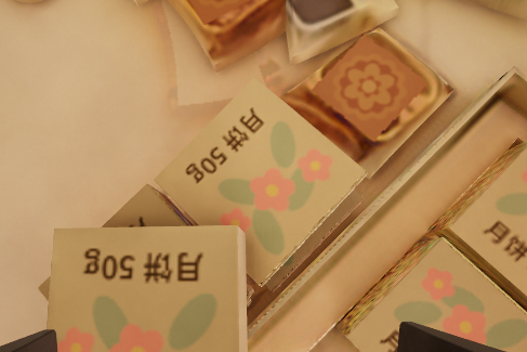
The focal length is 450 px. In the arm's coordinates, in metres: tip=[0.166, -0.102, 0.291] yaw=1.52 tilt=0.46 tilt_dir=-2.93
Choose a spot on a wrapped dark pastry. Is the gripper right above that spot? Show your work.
Wrapped dark pastry: at (346, 1)
Going straight down, the gripper lands at: (260, 298)
Error right in the picture ≈ 0.073 m
Error up in the picture ≈ 0.225 m
Picture right, in the arm's axes = (cos(yaw), sin(yaw)) = (cos(1.52), sin(1.52)) = (0.051, 0.999)
Picture up, in the arm's axes = (-sin(yaw), cos(yaw)) = (-0.999, 0.051)
Move = error right × picture right + error up × picture up = 0.073 × (0.051, 0.999) + 0.225 × (-0.999, 0.051) = (-0.221, 0.084) m
New position = tip + move = (0.166, -0.102) + (-0.221, 0.084) = (-0.055, -0.018) m
Distance to move = √((-0.221)² + 0.084²) = 0.236 m
Lined up (within 0.02 m)? 0.236 ≥ 0.02, so no
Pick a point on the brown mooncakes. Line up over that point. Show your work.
Brown mooncakes: at (226, 20)
Going straight down, the gripper lands at: (260, 298)
Error right in the picture ≈ -0.022 m
Error up in the picture ≈ 0.216 m
Picture right, in the arm's axes = (cos(yaw), sin(yaw)) = (cos(1.52), sin(1.52)) = (0.051, 0.999)
Picture up, in the arm's axes = (-sin(yaw), cos(yaw)) = (-0.999, 0.051)
Move = error right × picture right + error up × picture up = -0.022 × (0.051, 0.999) + 0.216 × (-0.999, 0.051) = (-0.217, -0.011) m
New position = tip + move = (0.166, -0.102) + (-0.217, -0.011) = (-0.051, -0.113) m
Distance to move = √((-0.217)² + (-0.011)²) = 0.217 m
Already lined up (within 0.02 m)? 0.217 ≥ 0.02, so no
